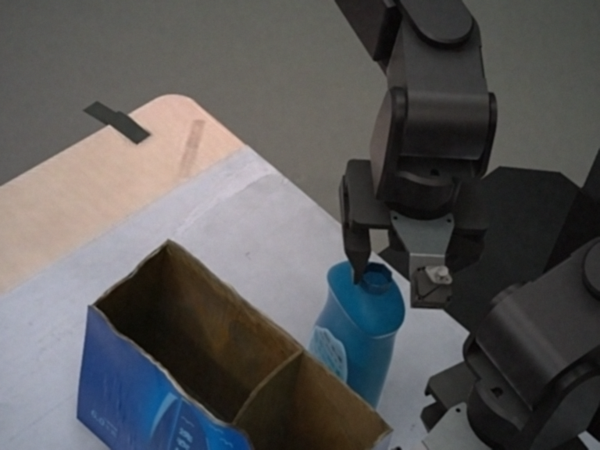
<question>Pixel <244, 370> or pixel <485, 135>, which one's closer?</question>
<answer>pixel <485, 135></answer>
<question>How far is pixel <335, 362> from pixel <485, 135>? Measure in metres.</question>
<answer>0.30 m</answer>
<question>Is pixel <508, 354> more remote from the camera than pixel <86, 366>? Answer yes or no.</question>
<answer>no</answer>
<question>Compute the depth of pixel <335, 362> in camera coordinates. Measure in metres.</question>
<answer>1.30 m</answer>
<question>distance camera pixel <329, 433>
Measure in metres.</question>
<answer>1.25 m</answer>
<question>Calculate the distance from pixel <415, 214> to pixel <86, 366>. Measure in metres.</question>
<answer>0.31 m</answer>
